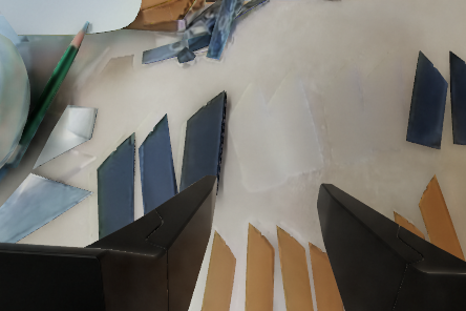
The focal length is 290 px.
Camera view: the green brush seen at 40,104 left or right of the gripper?
Left!
Does aligning the hand with pixel 8,132 involve moving right? (yes/no)
no
from the fingertips, is pixel 233,248 under 6 inches away
(yes/no)
yes
How much reach is still needed along the approach axis to get level with the green brush seen at 40,104? No need to be exact.
About 3 inches, forward only.
Estimate the camera's range to pixel 8,132. No need to be exact.
Pixel 8,132 sits about 6 inches away.
